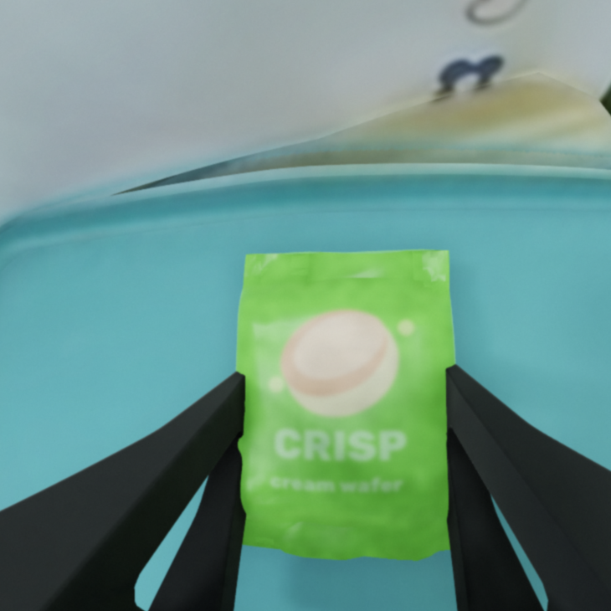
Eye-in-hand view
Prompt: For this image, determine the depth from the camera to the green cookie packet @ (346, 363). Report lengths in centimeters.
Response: 8.3 cm

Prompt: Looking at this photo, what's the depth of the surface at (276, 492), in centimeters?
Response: 8.0 cm

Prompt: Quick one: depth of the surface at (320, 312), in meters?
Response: 0.086 m

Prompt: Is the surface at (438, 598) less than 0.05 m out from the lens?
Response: no

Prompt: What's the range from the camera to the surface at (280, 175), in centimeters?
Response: 11.9 cm

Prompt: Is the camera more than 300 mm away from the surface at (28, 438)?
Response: no

